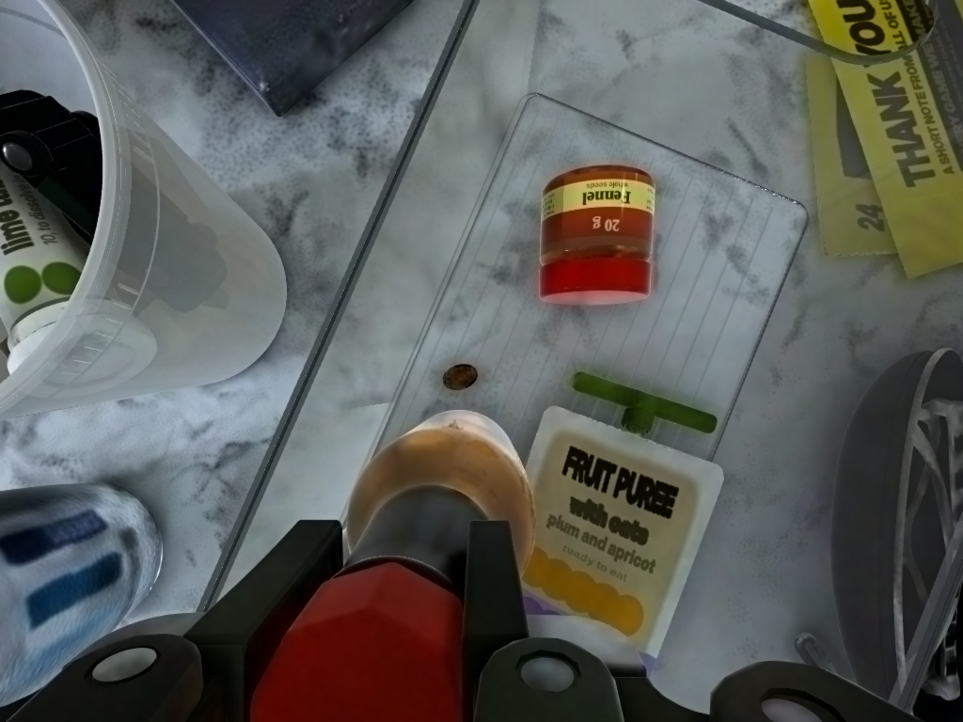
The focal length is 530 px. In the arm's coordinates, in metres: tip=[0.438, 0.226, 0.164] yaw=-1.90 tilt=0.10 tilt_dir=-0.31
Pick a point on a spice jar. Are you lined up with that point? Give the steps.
Spice jar: pixel (598, 209)
Going straight down, the gripper lands at: (453, 456)
Offset right in the picture ≈ 0.057 m
Offset up in the picture ≈ 0.098 m
Picture right, in the arm's axes = (cos(yaw), sin(yaw)) = (cos(-1.90), sin(-1.90)) = (-0.323, -0.946)
Picture up, in the arm's axes = (-sin(yaw), cos(yaw)) = (0.946, -0.323)
Move = offset right * picture right + offset up * picture up = 0.057 * (-0.323, -0.946) + 0.098 * (0.946, -0.323) = (0.074, -0.086) m
Goal = tip + move = (0.438, 0.226) + (0.074, -0.086) = (0.512, 0.140) m
Length of the move = sqrt(0.074^2 + (-0.086)^2) = 0.113 m
Lined up (within 0.02 m)? 0.113 >= 0.02, so no
